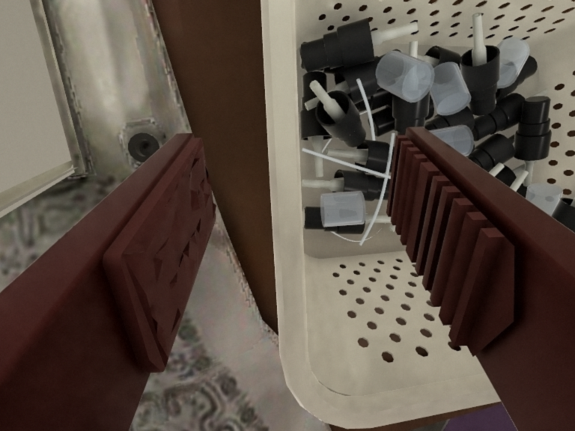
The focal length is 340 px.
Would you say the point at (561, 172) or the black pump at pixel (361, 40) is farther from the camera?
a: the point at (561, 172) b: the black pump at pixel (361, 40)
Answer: a
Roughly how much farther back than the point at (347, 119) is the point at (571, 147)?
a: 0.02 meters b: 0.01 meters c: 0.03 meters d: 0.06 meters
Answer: c
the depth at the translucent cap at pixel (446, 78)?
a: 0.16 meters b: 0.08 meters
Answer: a
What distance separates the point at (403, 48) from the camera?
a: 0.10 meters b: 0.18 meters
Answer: b
